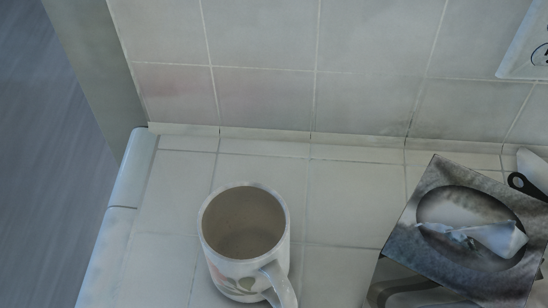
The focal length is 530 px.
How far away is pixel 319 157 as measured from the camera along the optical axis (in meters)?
0.64

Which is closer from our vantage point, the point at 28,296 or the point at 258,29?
the point at 258,29

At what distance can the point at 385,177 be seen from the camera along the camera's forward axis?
61.6cm

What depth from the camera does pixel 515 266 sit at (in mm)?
413

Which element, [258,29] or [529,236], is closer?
[529,236]

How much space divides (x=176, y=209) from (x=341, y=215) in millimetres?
184

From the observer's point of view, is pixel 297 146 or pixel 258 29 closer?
pixel 258 29

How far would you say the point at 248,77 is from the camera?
576 millimetres

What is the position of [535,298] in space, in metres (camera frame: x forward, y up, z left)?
(0.511, -0.139, -0.250)

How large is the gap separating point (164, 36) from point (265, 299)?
0.932 feet

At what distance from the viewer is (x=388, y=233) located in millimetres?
575

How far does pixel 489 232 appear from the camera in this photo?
0.41 meters

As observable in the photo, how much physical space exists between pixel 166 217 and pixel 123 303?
4.05 inches

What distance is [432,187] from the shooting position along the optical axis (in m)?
0.46

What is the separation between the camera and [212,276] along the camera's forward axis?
52.3cm

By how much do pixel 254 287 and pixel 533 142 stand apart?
370 millimetres

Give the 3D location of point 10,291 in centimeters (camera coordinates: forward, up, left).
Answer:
(150.5, -38.8, 74.3)
